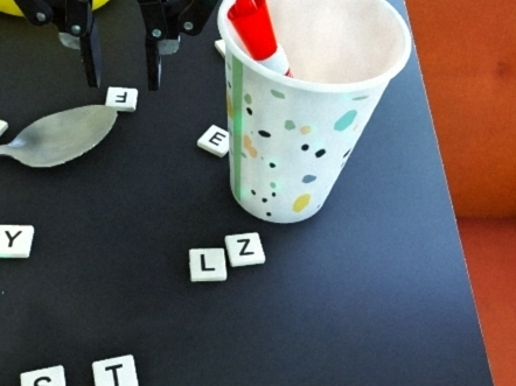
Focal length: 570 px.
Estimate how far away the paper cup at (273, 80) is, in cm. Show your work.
Physical size ≈ 7.6 cm
Edge pixels: (225, 52), (361, 132)
Size in pixels = sqrt((361 - 225)^2 + (132 - 52)^2) = 158 px
Distance from the camera = focal length * physical size / size in pixels = 570 * 7.6 / 158 = 27.4 cm
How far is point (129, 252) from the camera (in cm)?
31.4
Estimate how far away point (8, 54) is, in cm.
40.0
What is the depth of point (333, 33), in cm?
30.4
